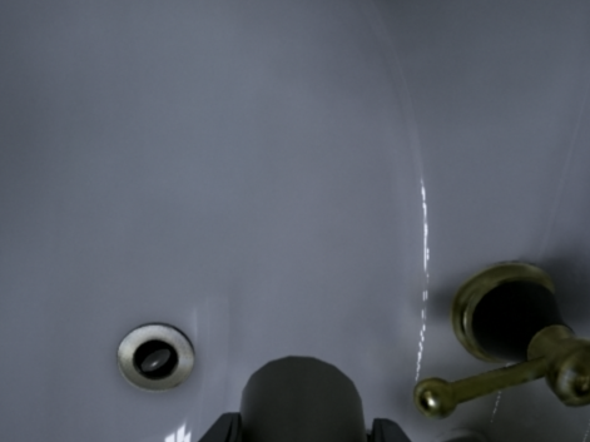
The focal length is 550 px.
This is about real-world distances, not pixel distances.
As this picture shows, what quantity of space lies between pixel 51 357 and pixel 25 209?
123 millimetres

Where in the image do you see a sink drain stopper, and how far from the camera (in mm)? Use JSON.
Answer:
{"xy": [158, 358], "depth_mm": 442}

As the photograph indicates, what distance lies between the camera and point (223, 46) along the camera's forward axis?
0.341 m

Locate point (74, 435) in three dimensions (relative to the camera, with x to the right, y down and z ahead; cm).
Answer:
(-18.4, 17.9, 44.1)

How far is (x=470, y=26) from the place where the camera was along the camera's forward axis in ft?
0.967

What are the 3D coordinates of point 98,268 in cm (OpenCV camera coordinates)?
(-15.0, 3.9, 42.4)

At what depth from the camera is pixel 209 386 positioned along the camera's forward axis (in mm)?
462

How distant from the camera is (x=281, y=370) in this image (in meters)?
0.102

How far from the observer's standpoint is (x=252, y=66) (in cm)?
34.6

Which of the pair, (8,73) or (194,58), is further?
(194,58)

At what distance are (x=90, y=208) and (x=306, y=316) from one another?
174mm

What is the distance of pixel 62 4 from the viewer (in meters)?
0.309

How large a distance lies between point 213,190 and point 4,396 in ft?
0.707

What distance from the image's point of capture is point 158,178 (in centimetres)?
40.7

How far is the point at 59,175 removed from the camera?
379 millimetres

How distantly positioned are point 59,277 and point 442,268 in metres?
0.275
